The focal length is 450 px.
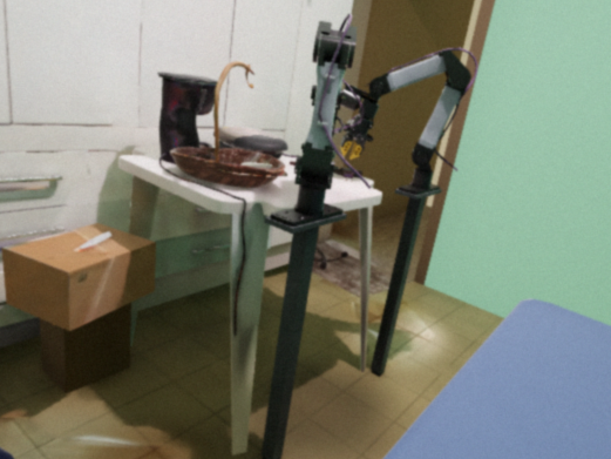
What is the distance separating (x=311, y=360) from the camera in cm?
178.0

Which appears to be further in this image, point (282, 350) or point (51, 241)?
point (51, 241)

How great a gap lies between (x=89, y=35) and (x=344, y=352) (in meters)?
1.439

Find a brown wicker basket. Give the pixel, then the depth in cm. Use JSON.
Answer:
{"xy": [195, 166], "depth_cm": 123.5}

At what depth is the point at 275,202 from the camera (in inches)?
46.27

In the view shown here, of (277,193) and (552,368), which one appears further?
(277,193)

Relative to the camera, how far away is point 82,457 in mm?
1210

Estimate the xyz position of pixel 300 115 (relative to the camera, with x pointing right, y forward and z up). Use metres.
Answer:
(-0.021, 2.181, 0.548)

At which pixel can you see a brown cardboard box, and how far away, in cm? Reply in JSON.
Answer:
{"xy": [66, 277], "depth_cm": 117.2}

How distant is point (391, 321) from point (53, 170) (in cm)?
123.3

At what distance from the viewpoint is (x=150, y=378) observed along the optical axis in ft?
5.063

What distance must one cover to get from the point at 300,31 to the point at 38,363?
5.396 feet

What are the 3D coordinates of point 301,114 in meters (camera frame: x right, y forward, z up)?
(-0.015, 2.184, 0.555)

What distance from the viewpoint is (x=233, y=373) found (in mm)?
1232

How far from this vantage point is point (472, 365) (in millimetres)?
957

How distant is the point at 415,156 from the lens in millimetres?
1471

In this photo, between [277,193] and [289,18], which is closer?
[277,193]

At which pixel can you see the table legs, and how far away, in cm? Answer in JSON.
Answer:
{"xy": [242, 407], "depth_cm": 126.4}

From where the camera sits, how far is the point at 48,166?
4.624 ft

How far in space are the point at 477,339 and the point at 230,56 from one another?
5.612 ft
